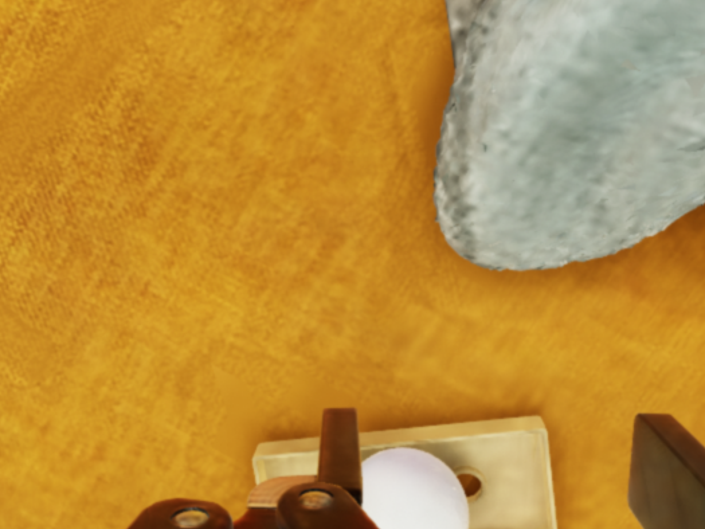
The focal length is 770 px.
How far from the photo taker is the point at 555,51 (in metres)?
0.160

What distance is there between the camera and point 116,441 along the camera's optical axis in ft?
0.801

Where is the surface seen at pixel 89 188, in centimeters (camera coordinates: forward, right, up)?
(22.6, -7.8, 2.3)

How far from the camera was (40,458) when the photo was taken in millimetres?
247

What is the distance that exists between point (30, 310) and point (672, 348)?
193 mm

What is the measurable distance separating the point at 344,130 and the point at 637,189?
84 mm

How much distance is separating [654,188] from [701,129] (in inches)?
0.67

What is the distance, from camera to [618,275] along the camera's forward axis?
0.222 metres

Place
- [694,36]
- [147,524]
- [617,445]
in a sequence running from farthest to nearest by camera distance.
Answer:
[617,445] > [694,36] > [147,524]

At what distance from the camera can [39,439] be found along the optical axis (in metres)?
0.245

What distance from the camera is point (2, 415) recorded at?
244mm

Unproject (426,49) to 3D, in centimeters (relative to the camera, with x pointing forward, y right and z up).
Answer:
(21.2, 2.0, 5.9)

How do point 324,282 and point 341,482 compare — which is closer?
point 341,482

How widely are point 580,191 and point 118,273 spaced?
0.444ft

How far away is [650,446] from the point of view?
0.153 m

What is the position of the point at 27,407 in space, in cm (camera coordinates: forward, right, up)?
(24.3, -10.4, -4.6)

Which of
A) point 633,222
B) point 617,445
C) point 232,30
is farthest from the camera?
point 617,445

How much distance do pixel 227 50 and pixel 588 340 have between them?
0.436 feet

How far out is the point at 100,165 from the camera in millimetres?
224

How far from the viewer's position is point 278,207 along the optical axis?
22.4cm

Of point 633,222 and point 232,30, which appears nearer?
point 633,222

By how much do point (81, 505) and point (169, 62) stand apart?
0.477 ft
